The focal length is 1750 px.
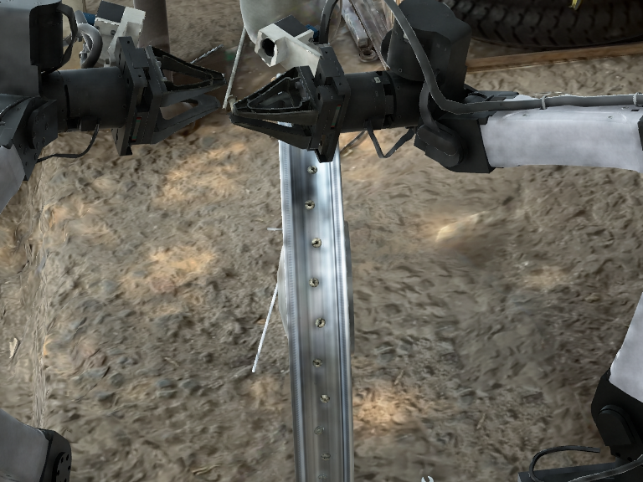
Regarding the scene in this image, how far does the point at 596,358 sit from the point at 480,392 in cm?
16.9

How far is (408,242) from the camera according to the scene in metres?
2.473

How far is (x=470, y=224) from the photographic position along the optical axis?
249.8cm

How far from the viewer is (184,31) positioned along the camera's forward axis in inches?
118.54

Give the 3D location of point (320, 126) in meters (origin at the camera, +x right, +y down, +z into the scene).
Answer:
(-0.001, -0.109, 1.666)

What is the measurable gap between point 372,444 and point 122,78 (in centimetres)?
68.4

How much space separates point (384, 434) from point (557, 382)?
238 mm

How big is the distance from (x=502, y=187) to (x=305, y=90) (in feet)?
3.125

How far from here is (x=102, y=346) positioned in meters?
2.277

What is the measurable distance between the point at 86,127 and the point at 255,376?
27.72 inches

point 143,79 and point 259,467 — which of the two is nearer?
point 143,79

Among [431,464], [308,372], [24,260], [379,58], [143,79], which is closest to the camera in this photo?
[143,79]

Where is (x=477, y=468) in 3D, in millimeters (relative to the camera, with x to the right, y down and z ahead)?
(185, 269, 2075)

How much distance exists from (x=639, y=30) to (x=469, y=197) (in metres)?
0.533

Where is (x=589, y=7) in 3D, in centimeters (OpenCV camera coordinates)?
(43.3, -37.7, 282.8)

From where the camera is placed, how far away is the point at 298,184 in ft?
5.774

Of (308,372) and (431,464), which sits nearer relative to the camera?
(308,372)

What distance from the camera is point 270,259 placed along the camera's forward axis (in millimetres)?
2436

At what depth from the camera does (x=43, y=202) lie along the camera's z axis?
2.666m

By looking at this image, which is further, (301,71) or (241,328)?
(241,328)

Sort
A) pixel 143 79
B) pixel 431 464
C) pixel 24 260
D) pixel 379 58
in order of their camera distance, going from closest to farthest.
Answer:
pixel 143 79
pixel 431 464
pixel 24 260
pixel 379 58

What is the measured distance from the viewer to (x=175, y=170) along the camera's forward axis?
2.641m

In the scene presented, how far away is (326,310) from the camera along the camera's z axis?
1.734 metres
